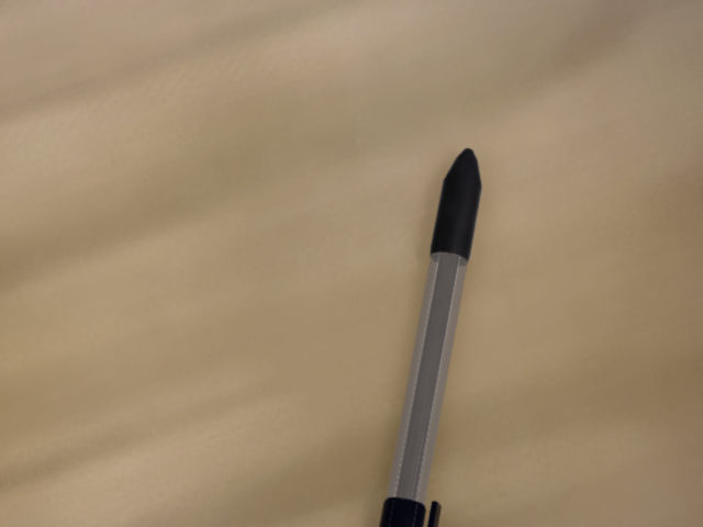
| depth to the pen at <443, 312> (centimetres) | 49.3 |
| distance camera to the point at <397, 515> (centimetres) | 47.5 |
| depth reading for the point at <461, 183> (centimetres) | 50.4 |
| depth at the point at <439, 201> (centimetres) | 50.7 |
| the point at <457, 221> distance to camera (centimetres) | 50.1 |
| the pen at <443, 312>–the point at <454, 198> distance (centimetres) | 3.1 |
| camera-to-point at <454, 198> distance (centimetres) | 50.3 |
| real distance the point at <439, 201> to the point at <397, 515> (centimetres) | 8.4 |
